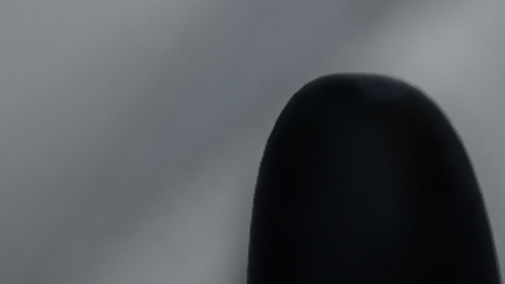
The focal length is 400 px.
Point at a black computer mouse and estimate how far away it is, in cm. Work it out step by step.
Position in the image: (390, 256)
Endpoints: (246, 282), (503, 282)
Apparent size = 503 - 246 = 257 px
True size ≈ 4.9 cm
Depth = focal length · true size / apparent size = 400 · 4.9 / 257 = 7.6 cm
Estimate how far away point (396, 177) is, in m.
0.078
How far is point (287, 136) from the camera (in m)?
0.089
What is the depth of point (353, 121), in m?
0.084
